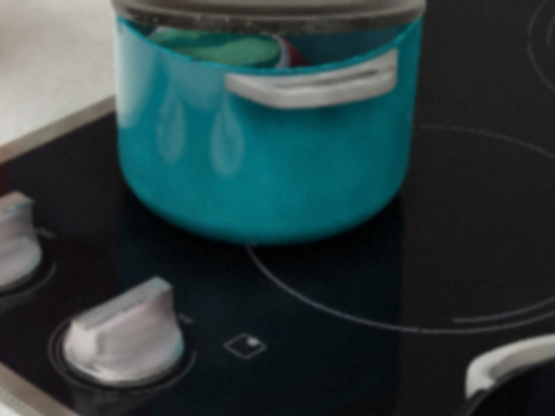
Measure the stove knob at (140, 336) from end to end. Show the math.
Physical size ≈ 4.1 cm
Endpoints: (74, 370), (176, 319)
Size in the image = √((176 − 74)² + (370 − 319)²) = 114 px
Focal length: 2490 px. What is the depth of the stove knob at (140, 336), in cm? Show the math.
Distance = focal length × physical size ÷ size in the image = 2490 × 4.1 ÷ 114 = 89.6 cm
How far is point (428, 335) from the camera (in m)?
0.87
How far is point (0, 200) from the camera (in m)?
0.89
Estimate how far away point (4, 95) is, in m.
1.01
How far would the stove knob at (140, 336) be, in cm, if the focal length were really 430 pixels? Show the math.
Distance = focal length × physical size ÷ size in the image = 430 × 4.1 ÷ 114 = 15.5 cm
